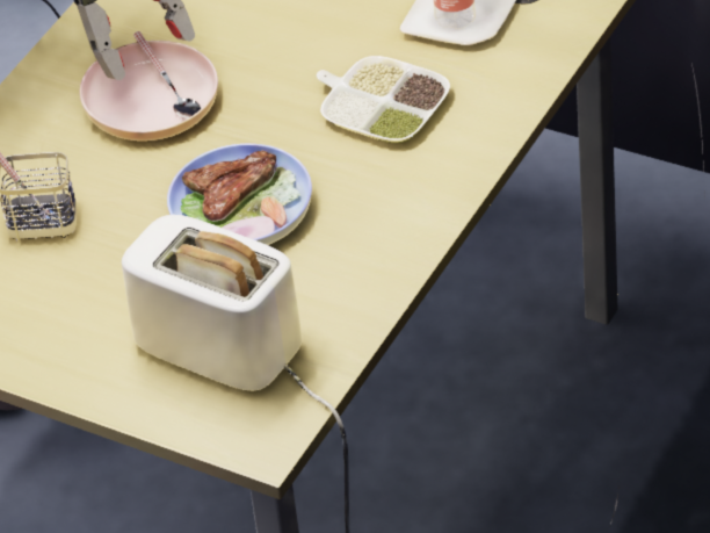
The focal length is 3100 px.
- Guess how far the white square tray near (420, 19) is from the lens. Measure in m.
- 4.74 metres
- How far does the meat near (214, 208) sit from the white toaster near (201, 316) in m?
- 0.33 metres
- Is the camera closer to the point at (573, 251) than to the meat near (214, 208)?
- No
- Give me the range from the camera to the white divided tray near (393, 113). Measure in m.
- 4.59 metres
